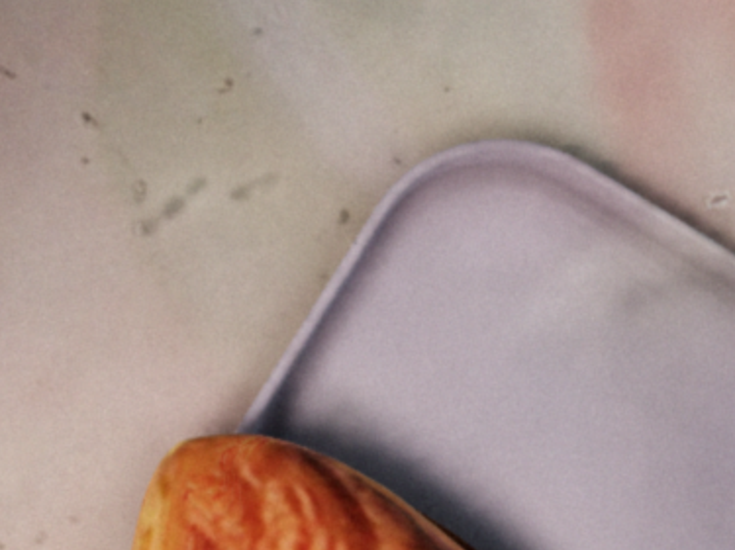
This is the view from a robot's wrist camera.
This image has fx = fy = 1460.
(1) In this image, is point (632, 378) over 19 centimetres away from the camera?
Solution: yes
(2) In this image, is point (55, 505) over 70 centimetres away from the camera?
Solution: no
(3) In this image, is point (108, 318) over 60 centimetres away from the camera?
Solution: no
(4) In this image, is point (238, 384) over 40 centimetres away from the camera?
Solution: no
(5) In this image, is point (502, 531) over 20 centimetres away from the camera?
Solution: yes
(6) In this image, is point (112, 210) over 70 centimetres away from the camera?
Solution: no
